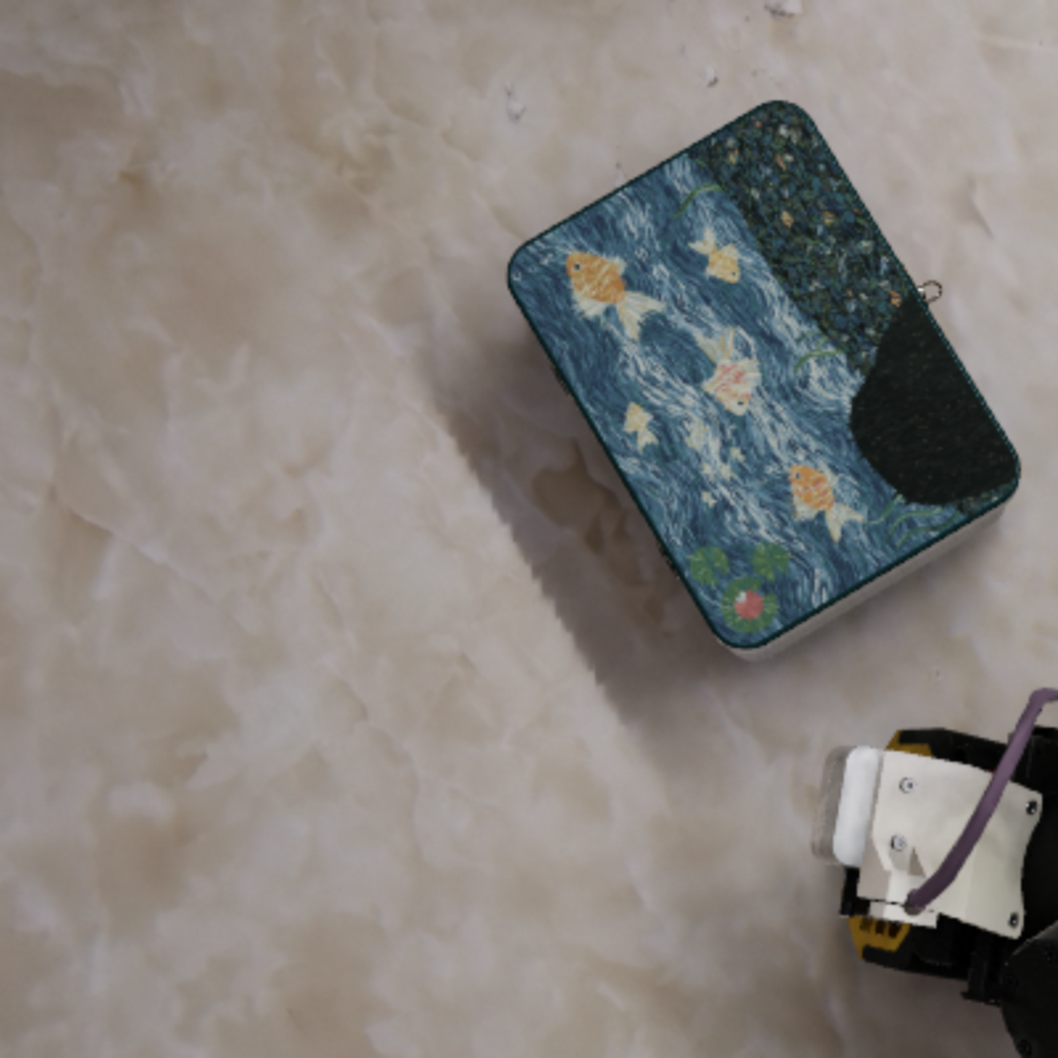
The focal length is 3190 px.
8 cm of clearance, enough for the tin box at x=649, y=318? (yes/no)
no
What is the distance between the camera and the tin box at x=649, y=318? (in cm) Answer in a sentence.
Judging by eye, the tin box at x=649, y=318 is 117.6 cm from the camera.
